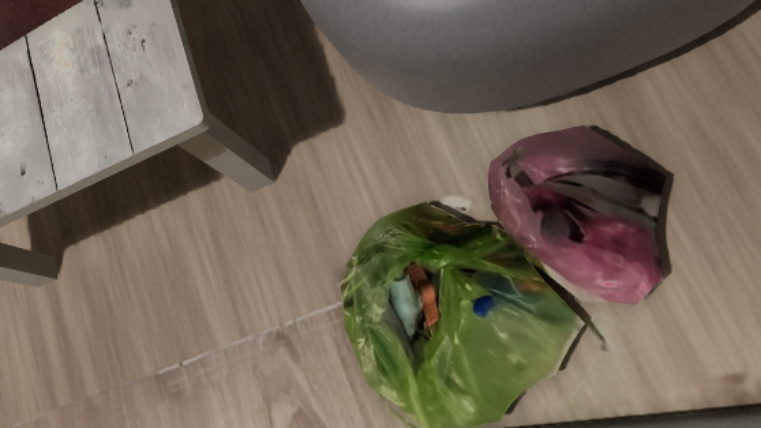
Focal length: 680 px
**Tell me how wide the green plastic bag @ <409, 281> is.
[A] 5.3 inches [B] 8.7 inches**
[B] 8.7 inches

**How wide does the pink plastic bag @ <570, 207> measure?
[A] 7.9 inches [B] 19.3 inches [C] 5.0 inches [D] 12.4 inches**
[A] 7.9 inches

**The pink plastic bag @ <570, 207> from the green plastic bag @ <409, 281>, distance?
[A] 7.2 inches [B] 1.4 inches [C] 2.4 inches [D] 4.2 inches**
[A] 7.2 inches

